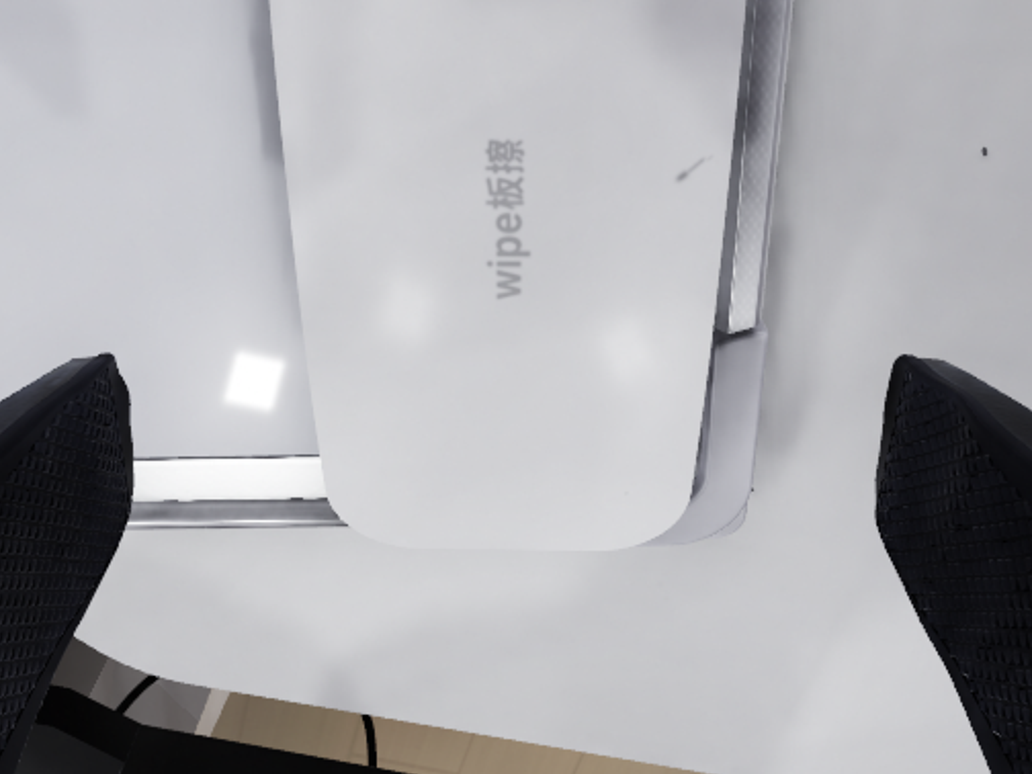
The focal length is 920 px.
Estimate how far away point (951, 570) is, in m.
0.102
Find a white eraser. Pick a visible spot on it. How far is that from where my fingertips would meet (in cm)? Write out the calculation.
Where the fingertips would meet: pixel (509, 419), depth ≈ 12.1 cm
White eraser: pixel (543, 119), depth ≈ 11.8 cm
Ahead = object depth - fingertip depth = 11.8 - 12.1 = -0.3 cm
Right of the fingertips ≈ 0.4 cm
Down from the fingertips ≈ -3.9 cm
Straight-line distance = sqrt(ahead^2 + right^2 + down^2) = sqrt((-0.3)^2 + 0.4^2 + (-3.9)^2) = 3.9 cm
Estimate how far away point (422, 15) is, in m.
0.114
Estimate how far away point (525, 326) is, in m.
0.130
